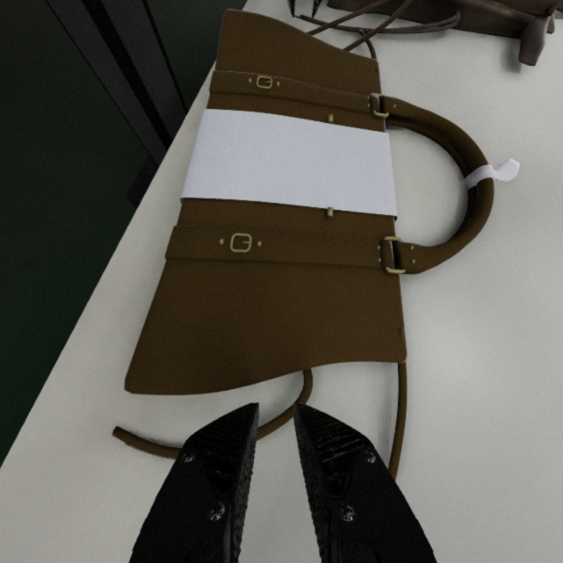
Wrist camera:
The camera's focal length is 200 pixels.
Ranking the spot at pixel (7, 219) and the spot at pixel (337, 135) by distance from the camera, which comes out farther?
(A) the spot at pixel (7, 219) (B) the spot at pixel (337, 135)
A

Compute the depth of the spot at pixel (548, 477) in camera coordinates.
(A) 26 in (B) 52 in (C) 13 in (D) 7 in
D

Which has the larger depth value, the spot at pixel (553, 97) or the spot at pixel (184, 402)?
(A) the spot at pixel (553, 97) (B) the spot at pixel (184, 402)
A

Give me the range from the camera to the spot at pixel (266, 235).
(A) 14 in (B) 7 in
B

